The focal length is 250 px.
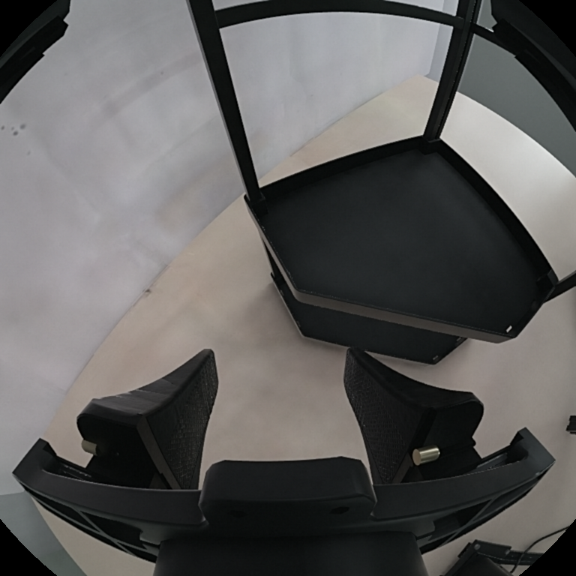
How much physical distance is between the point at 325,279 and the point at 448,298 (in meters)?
0.10

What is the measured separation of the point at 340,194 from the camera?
0.689ft

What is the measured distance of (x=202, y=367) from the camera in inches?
3.71

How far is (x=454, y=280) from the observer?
17.2 cm

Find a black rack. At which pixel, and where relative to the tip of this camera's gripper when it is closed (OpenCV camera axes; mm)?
(376,260), offset (70, -58, 65)

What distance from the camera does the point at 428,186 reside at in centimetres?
20.9

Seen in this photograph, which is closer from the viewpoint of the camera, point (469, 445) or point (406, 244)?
point (469, 445)

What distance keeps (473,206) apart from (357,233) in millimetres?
135

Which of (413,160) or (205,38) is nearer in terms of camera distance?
(205,38)

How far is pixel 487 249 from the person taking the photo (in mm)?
179

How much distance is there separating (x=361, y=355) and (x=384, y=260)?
0.10 metres

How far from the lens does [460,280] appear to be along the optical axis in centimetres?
17.1

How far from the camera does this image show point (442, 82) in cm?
14.7

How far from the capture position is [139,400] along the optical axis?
2.29 inches

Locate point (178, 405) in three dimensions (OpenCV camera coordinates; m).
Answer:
(-0.034, 0.036, 0.068)

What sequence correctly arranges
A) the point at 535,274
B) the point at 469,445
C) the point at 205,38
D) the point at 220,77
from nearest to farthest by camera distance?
the point at 469,445 < the point at 205,38 < the point at 220,77 < the point at 535,274

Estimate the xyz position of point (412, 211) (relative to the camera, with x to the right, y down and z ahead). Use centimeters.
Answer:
(10.9, -6.7, 19.8)

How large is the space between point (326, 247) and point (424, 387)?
138mm
